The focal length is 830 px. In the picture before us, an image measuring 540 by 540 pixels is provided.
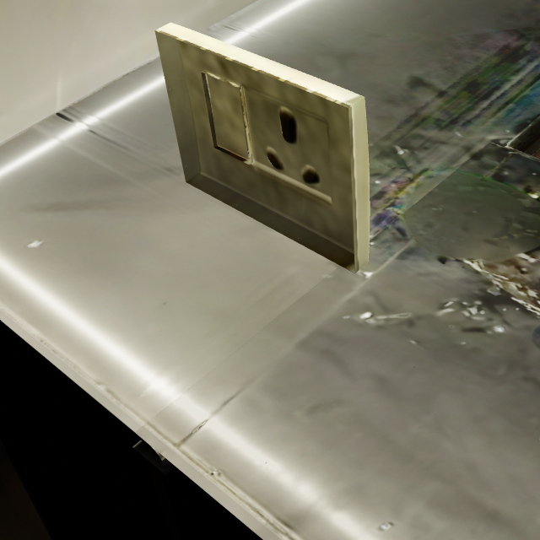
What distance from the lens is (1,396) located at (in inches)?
45.99

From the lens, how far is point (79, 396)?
86.2cm

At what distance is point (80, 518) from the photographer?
4.127ft

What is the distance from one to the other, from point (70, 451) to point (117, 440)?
0.731 feet

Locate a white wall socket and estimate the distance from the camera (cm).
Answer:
[296, 114], 36.8 cm

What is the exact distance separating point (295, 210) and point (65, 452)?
0.765 meters

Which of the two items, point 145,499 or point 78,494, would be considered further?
point 78,494

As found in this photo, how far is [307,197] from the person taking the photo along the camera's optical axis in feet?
1.298

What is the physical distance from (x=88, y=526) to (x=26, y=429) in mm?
191

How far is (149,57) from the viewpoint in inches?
50.16

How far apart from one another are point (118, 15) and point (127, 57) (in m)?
0.067

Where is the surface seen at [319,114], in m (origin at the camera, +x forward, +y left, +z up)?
(0.356, -0.021, 0.066)

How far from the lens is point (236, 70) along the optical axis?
38.0cm

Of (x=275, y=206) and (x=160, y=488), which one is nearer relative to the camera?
(x=275, y=206)

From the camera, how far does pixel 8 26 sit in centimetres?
107.6

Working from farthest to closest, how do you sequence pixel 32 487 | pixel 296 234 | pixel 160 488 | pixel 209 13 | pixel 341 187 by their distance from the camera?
pixel 32 487 → pixel 209 13 → pixel 160 488 → pixel 296 234 → pixel 341 187

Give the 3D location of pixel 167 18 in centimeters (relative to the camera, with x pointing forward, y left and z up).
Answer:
(126.8, 15.6, 38.2)

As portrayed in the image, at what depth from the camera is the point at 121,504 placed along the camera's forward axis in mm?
1006
